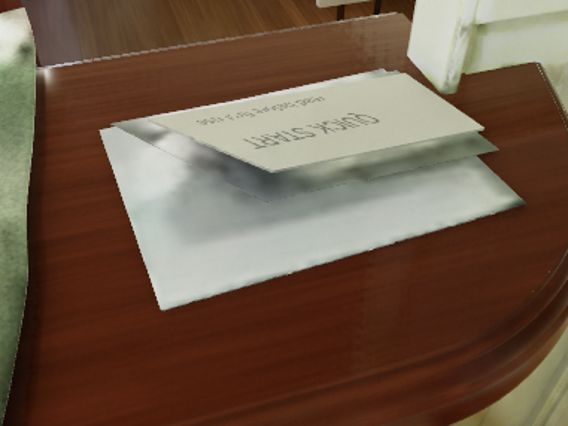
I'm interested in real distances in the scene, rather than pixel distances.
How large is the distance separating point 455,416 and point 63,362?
0.514ft

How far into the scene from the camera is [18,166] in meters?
0.304

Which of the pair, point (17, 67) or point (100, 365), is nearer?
point (100, 365)

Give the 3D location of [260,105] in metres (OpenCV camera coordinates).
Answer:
(-0.013, -0.060, 0.349)

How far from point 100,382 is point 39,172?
128 mm

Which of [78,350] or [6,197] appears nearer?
[78,350]

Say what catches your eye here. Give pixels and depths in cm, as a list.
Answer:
- papers (401,142): 32.8 cm

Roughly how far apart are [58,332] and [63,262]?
1.44 inches

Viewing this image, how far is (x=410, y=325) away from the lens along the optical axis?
254 millimetres

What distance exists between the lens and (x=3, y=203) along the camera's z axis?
0.284m

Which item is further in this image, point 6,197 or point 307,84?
point 307,84

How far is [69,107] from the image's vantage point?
0.353 m

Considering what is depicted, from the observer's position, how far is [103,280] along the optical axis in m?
0.268

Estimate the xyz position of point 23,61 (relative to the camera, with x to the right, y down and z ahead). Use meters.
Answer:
(-0.154, -0.089, 0.371)

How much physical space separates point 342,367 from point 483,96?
7.81 inches

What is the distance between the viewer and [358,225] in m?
0.290

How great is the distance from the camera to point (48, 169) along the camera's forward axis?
317 mm

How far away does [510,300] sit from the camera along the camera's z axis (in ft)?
0.865
